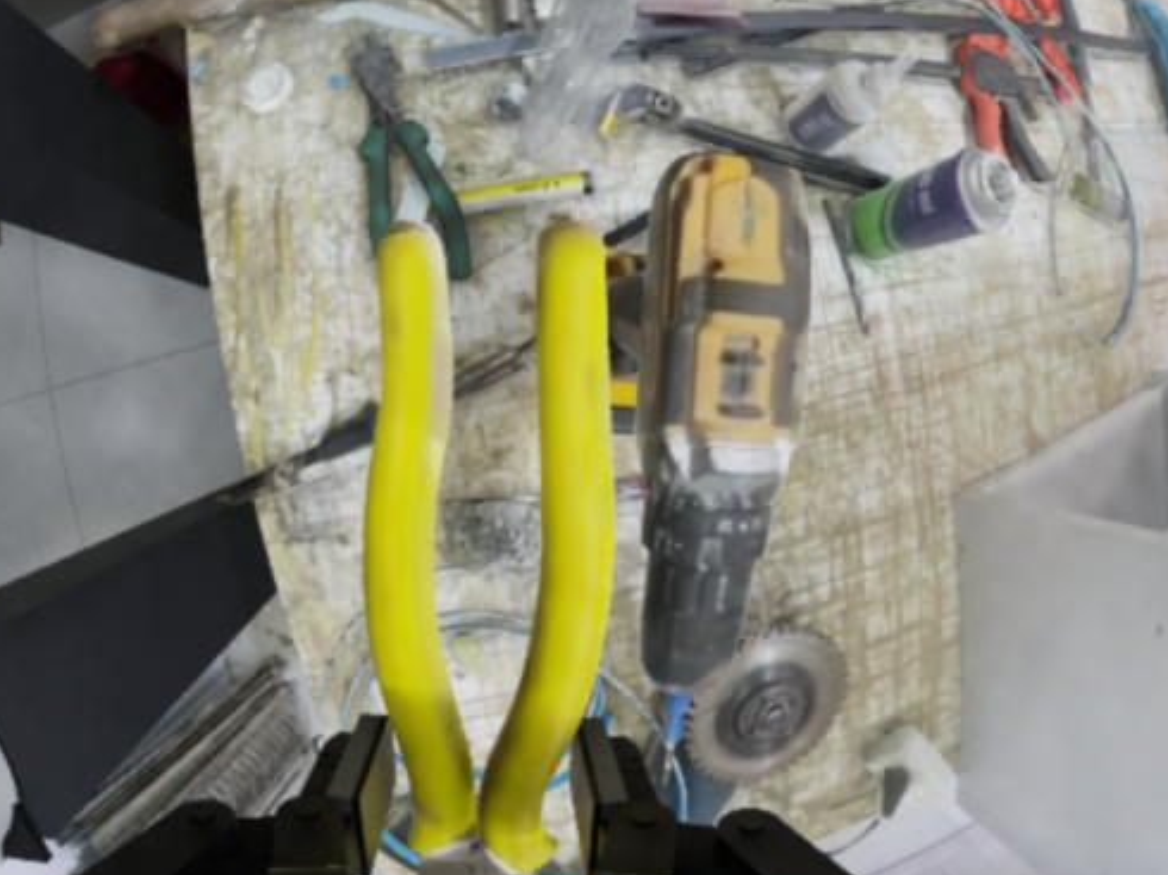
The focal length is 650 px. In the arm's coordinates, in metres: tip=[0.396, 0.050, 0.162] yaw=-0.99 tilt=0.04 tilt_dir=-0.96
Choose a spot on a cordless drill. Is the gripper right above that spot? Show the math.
Cordless drill: at (728, 401)
Spot straight below the gripper: (477, 521)
Offset right in the picture ≈ 0.080 m
Offset up in the picture ≈ 0.080 m
Picture right, in the arm's axes = (cos(yaw), sin(yaw)) = (cos(-0.99), sin(-0.99)) = (0.549, -0.836)
Picture up, in the arm's axes = (-sin(yaw), cos(yaw)) = (0.836, 0.549)
Move = offset right · picture right + offset up · picture up = 0.080 · (0.549, -0.836) + 0.080 · (0.836, 0.549) = (0.111, -0.023) m
New position = tip + move = (0.396, 0.050) + (0.111, -0.023) = (0.507, 0.027) m
Length of the move = √(0.111² + (-0.023)²) = 0.113 m
Lined up (within 0.02 m)? 0.113 ≥ 0.02, so no
